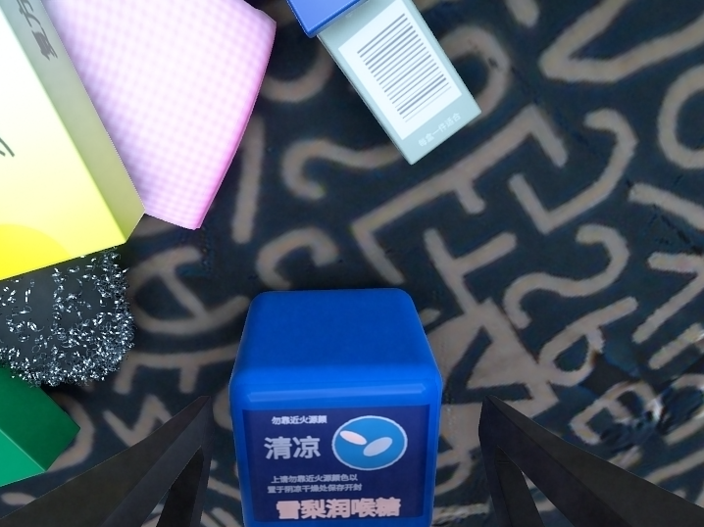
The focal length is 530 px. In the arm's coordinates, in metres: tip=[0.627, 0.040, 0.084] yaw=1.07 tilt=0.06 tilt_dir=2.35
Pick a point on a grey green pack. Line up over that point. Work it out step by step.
Grey green pack: at (390, 33)
Going straight down, the gripper lands at: (342, 352)
Gap right in the picture ≈ 0.009 m
Gap up in the picture ≈ 0.100 m
Picture right, in the arm's axes = (cos(yaw), sin(yaw)) = (cos(1.07), sin(1.07)) = (0.480, 0.877)
Picture up, in the arm's axes = (-sin(yaw), cos(yaw)) = (-0.877, 0.480)
Move = gap right × picture right + gap up × picture up = 0.009 × (0.480, 0.877) + 0.100 × (-0.877, 0.480) = (-0.083, 0.056) m
Target = tip + move = (0.627, 0.040) + (-0.083, 0.056) = (0.544, 0.096) m
Distance to move = √((-0.083)² + 0.056²) = 0.100 m
Lined up before moving (within 0.02 m)? 0.100 ≥ 0.02, so no
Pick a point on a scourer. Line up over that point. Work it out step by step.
Scourer: at (13, 317)
Going straight down, the gripper lands at: (342, 352)
Gap right in the picture ≈ -0.093 m
Gap up in the picture ≈ 0.028 m
Picture right, in the arm's axes = (cos(yaw), sin(yaw)) = (cos(1.07), sin(1.07)) = (0.480, 0.877)
Picture up, in the arm's axes = (-sin(yaw), cos(yaw)) = (-0.877, 0.480)
Move = gap right × picture right + gap up × picture up = -0.093 × (0.480, 0.877) + 0.028 × (-0.877, 0.480) = (-0.069, -0.068) m
Target = tip + move = (0.627, 0.040) + (-0.069, -0.068) = (0.558, -0.028) m
Distance to move = √((-0.069)² + (-0.068)²) = 0.097 m
Lined up before moving (within 0.02 m)? 0.097 ≥ 0.02, so no
